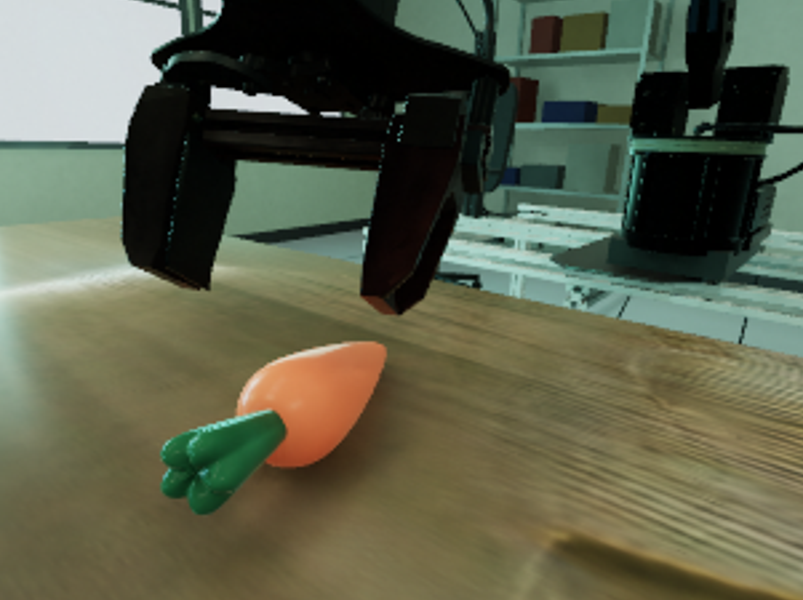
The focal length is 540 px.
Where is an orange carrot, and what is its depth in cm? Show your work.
Pixel: (313, 409)
Edge pixels: (252, 378), (297, 466)
Span in the image = √((297 - 252)² + (466 - 378)²) = 99 px
Actual span ≈ 2.6 cm
Depth = focal length · actual span / span in the image = 540 · 2.6 / 99 = 14.2 cm
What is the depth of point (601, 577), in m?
0.118
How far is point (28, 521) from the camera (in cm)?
12.8
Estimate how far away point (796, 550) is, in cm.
12.8
